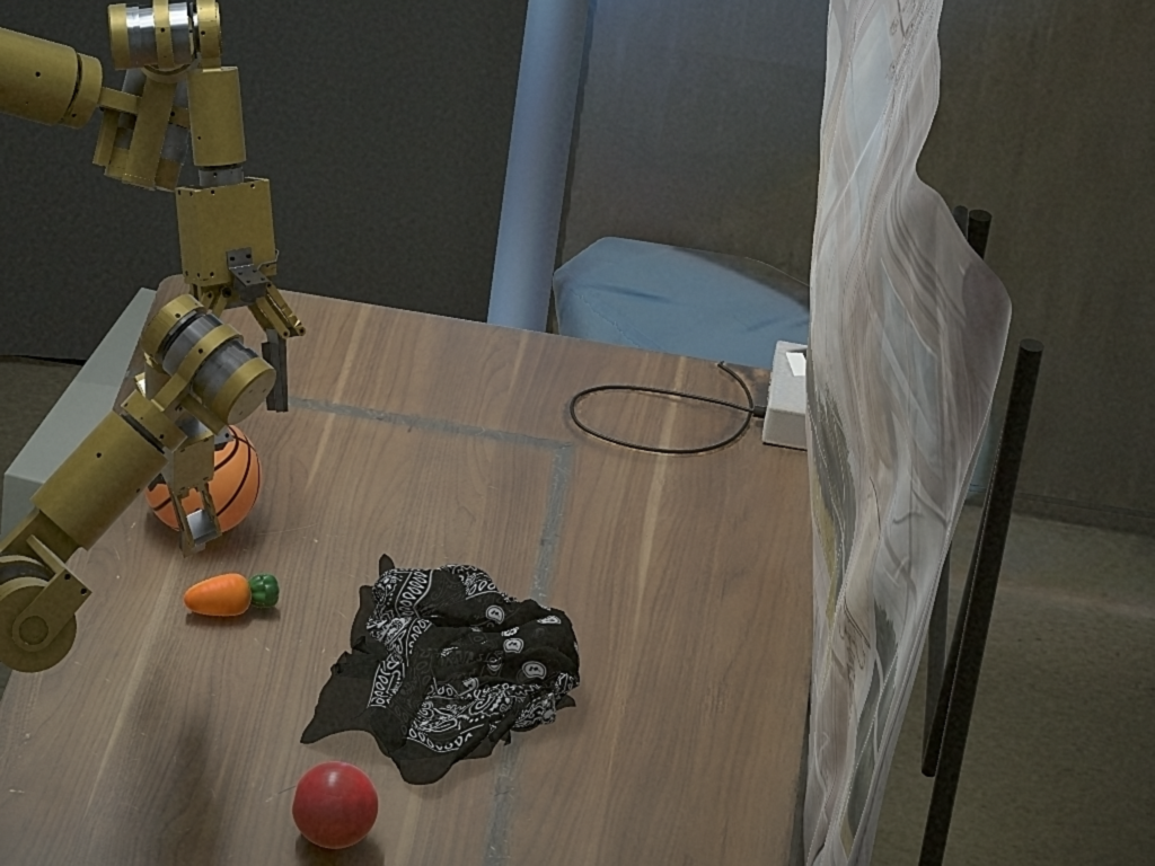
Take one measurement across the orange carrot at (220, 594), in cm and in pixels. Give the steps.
True size ≈ 9.1 cm
Endpoints: (183, 596), (278, 593)
Size in the image = √((278 − 183)² + (596 − 593)²) = 95 px
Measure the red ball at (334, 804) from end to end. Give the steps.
True size ≈ 7.8 cm
Endpoints: (334, 761), (334, 849)
Size in the image = 849 − 761 = 88 px
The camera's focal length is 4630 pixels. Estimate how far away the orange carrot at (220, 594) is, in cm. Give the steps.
Depth = focal length × true size ÷ size in the image = 4630 × 9.1 ÷ 95 = 443.5 cm
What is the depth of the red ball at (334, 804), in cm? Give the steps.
Depth = focal length × true size ÷ size in the image = 4630 × 7.8 ÷ 88 = 410.4 cm
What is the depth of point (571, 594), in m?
4.53
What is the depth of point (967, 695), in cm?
360.2
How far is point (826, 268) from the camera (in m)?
4.05
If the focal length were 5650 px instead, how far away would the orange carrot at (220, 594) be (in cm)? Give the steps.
Depth = focal length × true size ÷ size in the image = 5650 × 9.1 ÷ 95 = 541.2 cm
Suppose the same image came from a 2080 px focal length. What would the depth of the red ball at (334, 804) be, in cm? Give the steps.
Depth = focal length × true size ÷ size in the image = 2080 × 7.8 ÷ 88 = 184.4 cm
